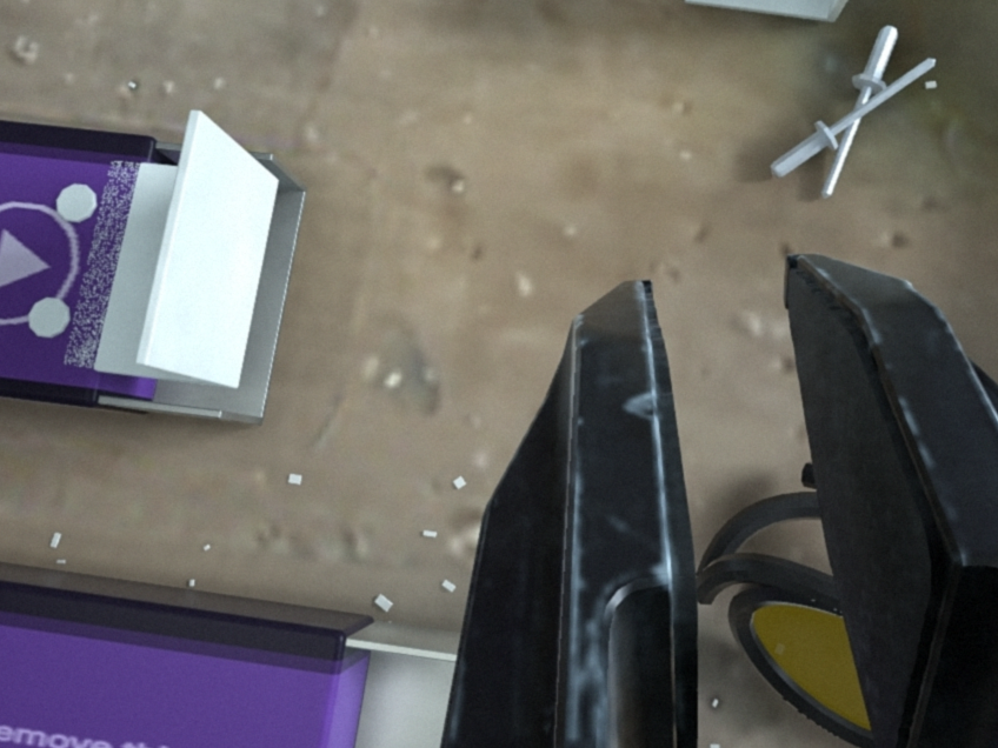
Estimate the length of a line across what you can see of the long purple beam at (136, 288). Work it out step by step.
Real size ≈ 5.5 cm
Opposite edges: (126, 413), (150, 136)
Apparent size = √((150 − 126)² + (413 − 136)²) = 278 px
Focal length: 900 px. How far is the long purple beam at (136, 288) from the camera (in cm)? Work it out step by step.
Depth = focal length × real size ÷ apparent size = 900 × 5.5 ÷ 278 = 17.8 cm
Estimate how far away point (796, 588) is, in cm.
15.1
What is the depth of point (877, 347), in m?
0.069
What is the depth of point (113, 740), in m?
0.158
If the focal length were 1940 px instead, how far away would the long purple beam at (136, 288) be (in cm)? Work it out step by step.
Depth = focal length × real size ÷ apparent size = 1940 × 5.5 ÷ 278 = 38.4 cm
